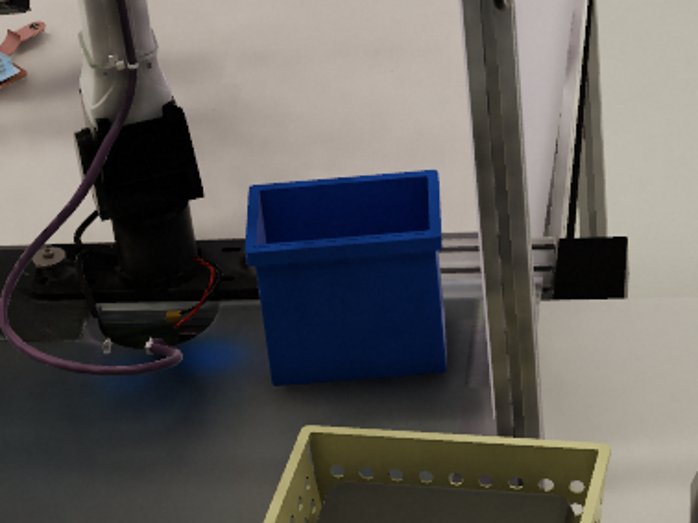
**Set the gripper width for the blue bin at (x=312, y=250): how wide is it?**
Just about 0.4 ft.

